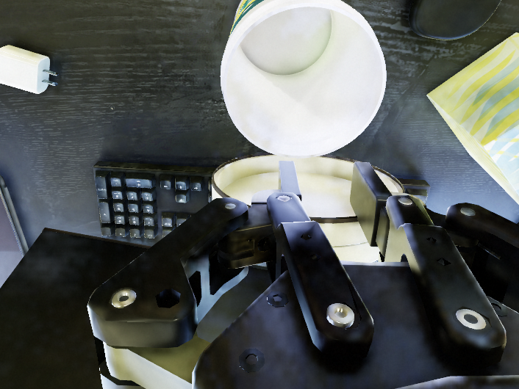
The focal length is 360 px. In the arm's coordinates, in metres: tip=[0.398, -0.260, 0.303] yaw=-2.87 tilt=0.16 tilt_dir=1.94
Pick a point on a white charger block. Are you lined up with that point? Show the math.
White charger block: at (32, 73)
Going straight down, the gripper lands at: (286, 48)
Error right in the image ~ -0.278 m
Error up in the image ~ -0.026 m
Image right, in the arm's axes = (cos(yaw), sin(yaw)) = (cos(-2.87), sin(-2.87)) = (-0.963, -0.268)
Image up, in the arm's axes = (-sin(yaw), cos(yaw)) = (0.268, -0.963)
Move = error right * image right + error up * image up = -0.278 * (-0.963, -0.268) + (-0.026) * (0.268, -0.963) = (0.261, 0.100) m
Goal = tip + move = (0.398, -0.260) + (0.261, 0.100) = (0.659, -0.160) m
Length of the move = sqrt(0.261**2 + 0.100**2) = 0.280 m
Lined up (within 0.02 m)? 0.280 >= 0.02, so no
